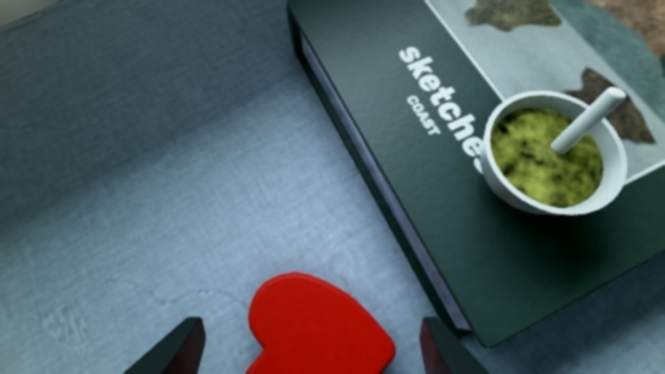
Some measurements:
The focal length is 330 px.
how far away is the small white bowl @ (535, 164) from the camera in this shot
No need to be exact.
4 inches

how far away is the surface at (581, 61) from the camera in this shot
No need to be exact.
5 inches

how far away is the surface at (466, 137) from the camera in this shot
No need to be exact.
5 inches

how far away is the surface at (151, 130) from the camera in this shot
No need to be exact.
7 inches

